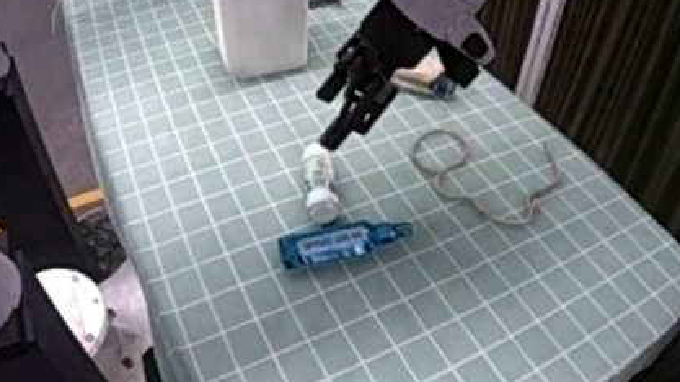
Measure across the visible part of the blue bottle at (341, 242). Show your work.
True size ≈ 13.3 cm
Edges: (280, 255), (395, 232)
Size in the image = √((395 − 280)² + (255 − 232)²) = 117 px
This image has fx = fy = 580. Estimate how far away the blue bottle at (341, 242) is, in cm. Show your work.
Depth = focal length × true size ÷ size in the image = 580 × 13.3 ÷ 117 = 65.9 cm
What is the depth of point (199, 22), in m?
1.009
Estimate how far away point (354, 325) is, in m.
0.604
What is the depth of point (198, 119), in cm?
81.3
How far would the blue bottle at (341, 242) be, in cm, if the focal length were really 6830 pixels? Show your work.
Depth = focal length × true size ÷ size in the image = 6830 × 13.3 ÷ 117 = 776.4 cm
